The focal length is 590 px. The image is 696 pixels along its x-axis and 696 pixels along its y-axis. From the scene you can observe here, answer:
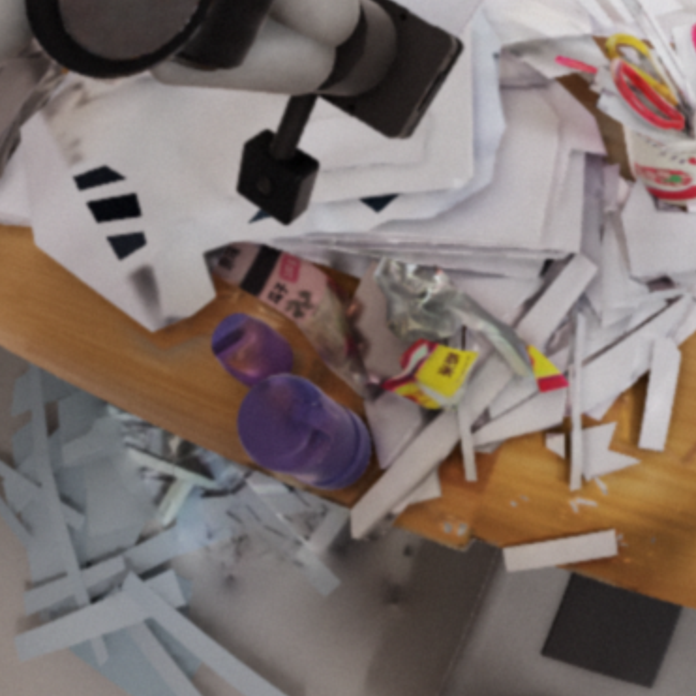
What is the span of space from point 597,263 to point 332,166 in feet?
0.883

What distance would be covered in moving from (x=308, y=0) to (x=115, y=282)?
52.1 cm

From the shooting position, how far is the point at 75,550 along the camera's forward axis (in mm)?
1457

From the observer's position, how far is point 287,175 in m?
0.311

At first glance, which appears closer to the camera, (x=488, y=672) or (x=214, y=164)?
(x=214, y=164)

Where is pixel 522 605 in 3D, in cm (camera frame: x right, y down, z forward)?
(28.7, 42.5, 88.9)

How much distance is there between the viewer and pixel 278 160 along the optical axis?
0.312 meters

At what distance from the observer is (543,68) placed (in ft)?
1.769

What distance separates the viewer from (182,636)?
119.1 centimetres

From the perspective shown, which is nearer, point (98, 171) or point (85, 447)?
point (98, 171)

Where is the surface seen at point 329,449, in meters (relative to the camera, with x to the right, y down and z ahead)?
(-0.014, 0.075, 0.435)

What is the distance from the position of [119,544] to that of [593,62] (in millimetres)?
1477

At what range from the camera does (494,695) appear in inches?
33.33

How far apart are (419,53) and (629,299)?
0.295 metres

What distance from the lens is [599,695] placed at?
787 mm

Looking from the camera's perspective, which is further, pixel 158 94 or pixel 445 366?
pixel 158 94

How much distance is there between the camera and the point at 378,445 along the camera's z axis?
0.510 metres
